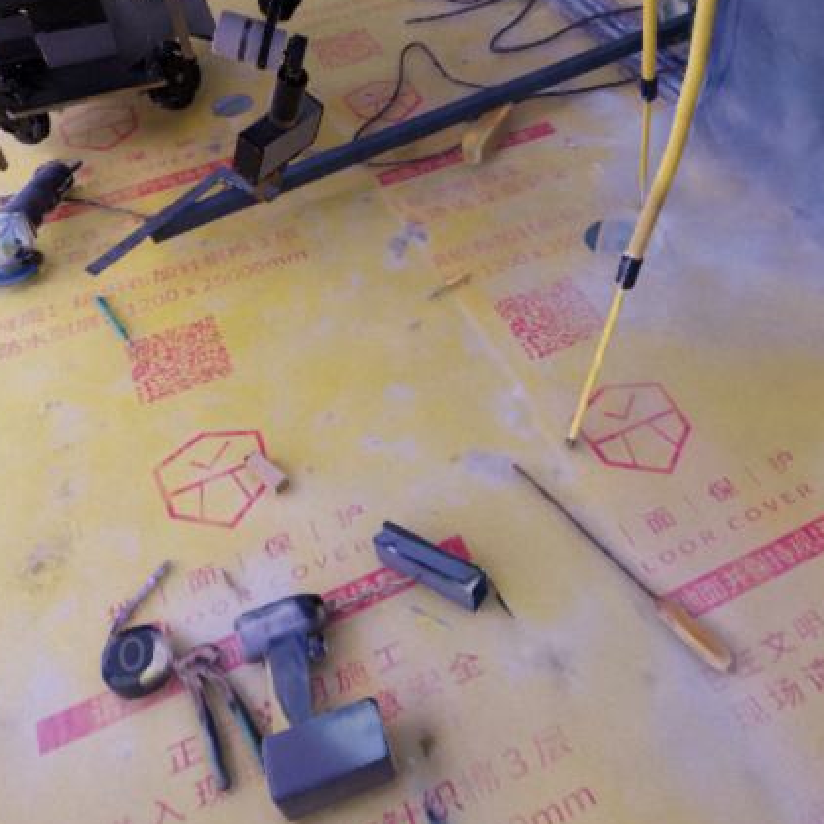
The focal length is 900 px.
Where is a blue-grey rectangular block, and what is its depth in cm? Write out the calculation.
Location: (410, 559)
Opposite edges: (373, 536), (485, 594)
Span in pixels = sqrt((485 - 373)**2 + (594 - 536)**2) = 126 px
Actual span ~ 15.3 cm
Distance from the camera = focal length * actual span / span in pixels = 900 * 15.3 / 126 = 109.3 cm
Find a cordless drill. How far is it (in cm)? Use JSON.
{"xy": [280, 634], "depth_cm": 100.9}
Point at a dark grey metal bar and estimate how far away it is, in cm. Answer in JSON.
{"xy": [600, 58], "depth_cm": 181.2}
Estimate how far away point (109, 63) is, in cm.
173.8
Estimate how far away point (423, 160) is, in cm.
171.6
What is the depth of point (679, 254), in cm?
150.5
